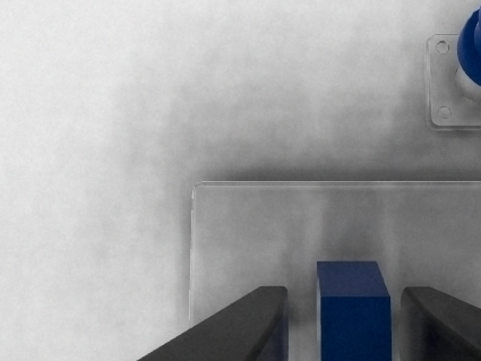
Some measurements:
Determine, in the wrist camera frame, whether the TCP must shift up or down to point straight at the spot at (391,22). up
if the hand moves 4.4 cm straight ahead, does it still fall short of the spot at (367,74) no
Measure the sideways offset of the spot at (367,74) from the jaws. Answer in centimetres. 0.6 right
Determine if the end effector, advanced 8 cm along its pointing direction, would still be short of the spot at (391,22). no
